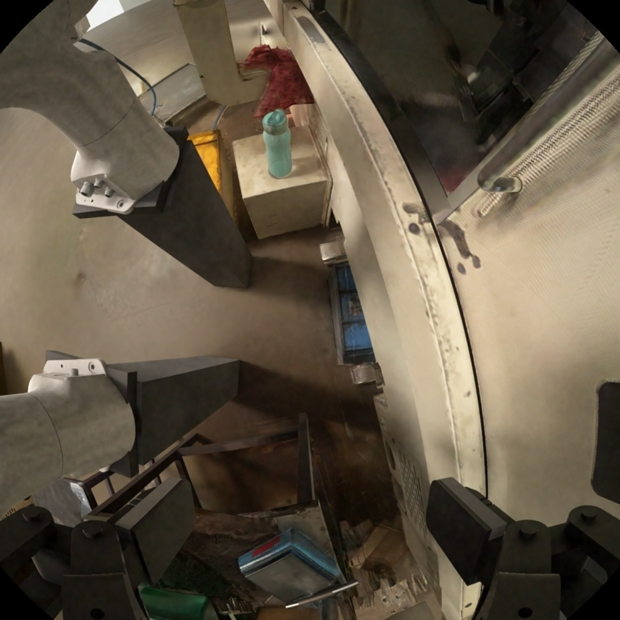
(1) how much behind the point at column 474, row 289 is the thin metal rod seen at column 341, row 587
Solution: 0.060 metres.
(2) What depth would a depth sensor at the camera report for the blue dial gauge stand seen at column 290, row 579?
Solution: 0.277 metres.
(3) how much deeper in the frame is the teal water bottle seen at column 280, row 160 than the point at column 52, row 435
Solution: 0.514 metres.
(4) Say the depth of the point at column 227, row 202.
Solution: 0.972 metres.
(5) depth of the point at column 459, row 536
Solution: 0.052 metres.
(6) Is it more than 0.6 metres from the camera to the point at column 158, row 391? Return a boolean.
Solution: False
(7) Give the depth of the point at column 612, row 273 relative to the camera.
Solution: 0.077 metres.
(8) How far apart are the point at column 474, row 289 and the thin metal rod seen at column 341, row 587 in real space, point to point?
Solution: 0.454 metres.
